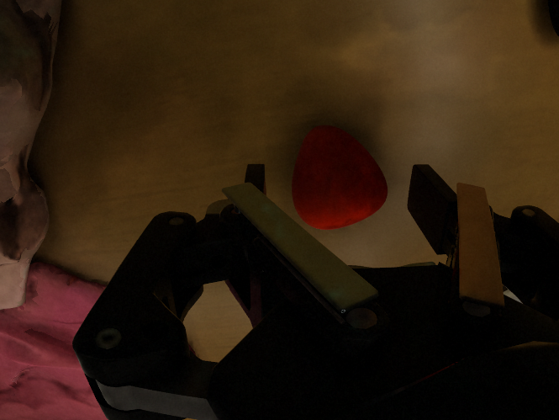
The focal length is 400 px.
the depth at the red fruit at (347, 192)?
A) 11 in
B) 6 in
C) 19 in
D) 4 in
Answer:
B) 6 in
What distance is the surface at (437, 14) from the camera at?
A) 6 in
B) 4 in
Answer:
A) 6 in
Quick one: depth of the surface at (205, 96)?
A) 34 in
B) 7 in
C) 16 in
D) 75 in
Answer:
B) 7 in
